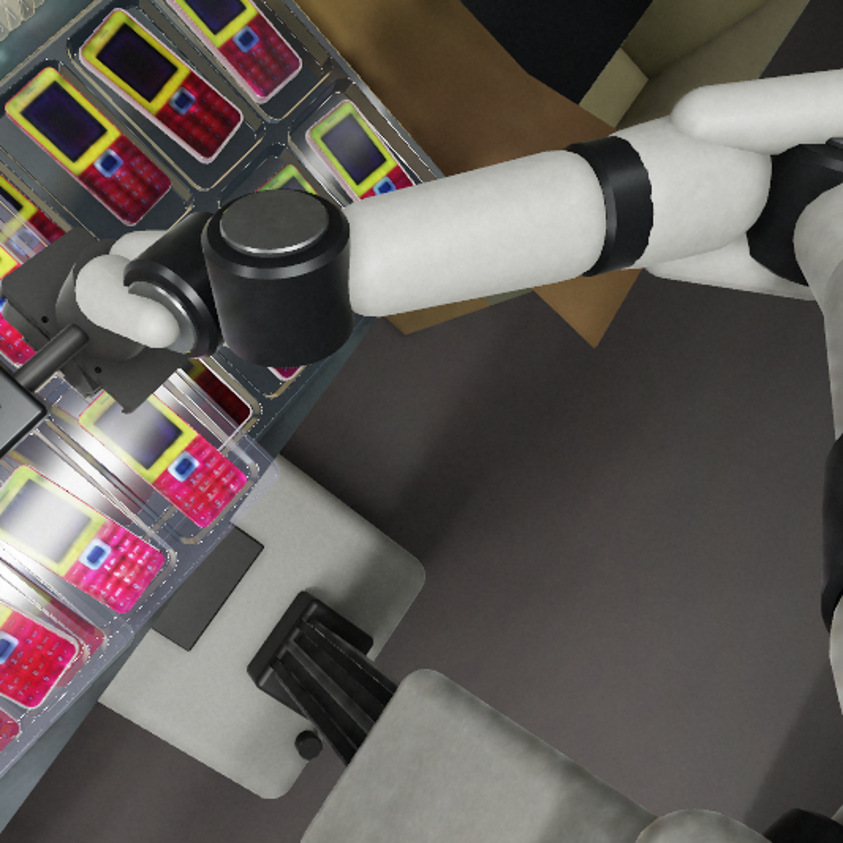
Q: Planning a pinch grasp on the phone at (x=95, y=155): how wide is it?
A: approximately 52 millimetres
